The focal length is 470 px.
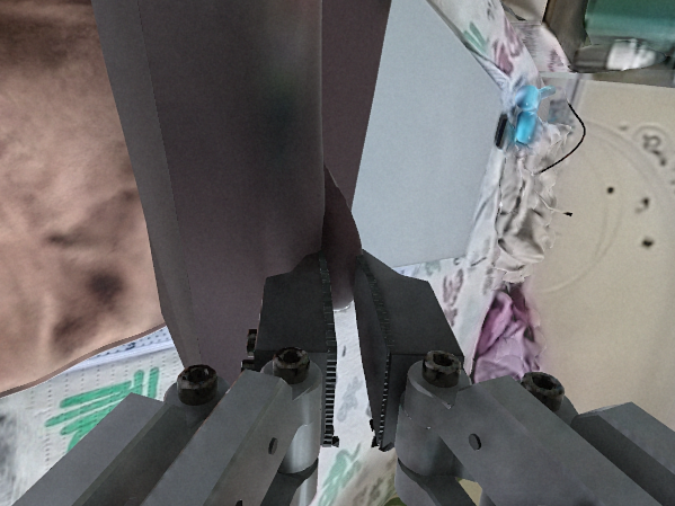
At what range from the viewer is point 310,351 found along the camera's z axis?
0.076 meters

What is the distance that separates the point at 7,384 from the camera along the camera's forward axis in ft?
0.790

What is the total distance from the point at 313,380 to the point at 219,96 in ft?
0.222

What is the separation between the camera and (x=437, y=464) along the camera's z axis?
0.073m

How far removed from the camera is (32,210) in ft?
0.712

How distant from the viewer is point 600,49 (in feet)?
4.708

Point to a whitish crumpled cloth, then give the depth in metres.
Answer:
(522, 214), 1.363 metres

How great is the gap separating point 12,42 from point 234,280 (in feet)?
0.517

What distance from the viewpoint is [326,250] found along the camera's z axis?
12.4cm

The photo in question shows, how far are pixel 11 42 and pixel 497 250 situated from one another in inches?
57.97

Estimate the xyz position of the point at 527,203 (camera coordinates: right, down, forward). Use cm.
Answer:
(55.0, -14.7, 138.4)

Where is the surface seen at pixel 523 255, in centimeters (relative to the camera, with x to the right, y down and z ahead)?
(53.9, 0.3, 139.7)

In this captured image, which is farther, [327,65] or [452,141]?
[452,141]

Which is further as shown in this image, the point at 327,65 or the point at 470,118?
the point at 470,118

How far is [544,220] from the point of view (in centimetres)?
144.8

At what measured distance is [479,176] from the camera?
110.8 centimetres

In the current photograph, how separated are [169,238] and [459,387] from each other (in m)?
0.110

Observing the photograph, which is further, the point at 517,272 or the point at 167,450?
the point at 517,272
